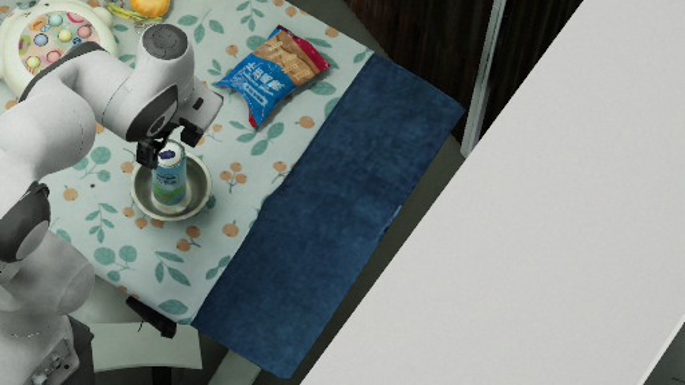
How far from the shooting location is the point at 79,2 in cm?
423.0

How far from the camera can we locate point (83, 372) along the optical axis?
4.106m

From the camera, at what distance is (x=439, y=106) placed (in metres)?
4.213

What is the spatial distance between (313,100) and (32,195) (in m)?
0.965

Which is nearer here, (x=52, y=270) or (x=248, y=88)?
(x=52, y=270)

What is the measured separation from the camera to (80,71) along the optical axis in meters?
3.647

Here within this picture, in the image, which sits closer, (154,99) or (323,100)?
(154,99)

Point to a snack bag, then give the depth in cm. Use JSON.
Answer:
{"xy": [265, 84], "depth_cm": 417.0}

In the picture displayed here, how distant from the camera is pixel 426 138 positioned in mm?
4184

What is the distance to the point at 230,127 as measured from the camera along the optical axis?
4.169 m

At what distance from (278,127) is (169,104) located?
0.535m

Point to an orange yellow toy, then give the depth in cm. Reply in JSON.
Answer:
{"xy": [151, 6], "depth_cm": 423.0}

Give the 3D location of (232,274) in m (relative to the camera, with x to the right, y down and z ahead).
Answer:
(-0.182, 0.136, 4.052)

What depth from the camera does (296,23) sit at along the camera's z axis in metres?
4.265

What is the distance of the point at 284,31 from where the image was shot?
4228 millimetres

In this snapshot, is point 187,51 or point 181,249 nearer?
point 187,51

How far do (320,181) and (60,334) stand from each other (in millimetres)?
539

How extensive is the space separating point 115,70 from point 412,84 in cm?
73.3

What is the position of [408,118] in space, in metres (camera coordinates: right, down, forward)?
(0.113, -0.127, 4.199)
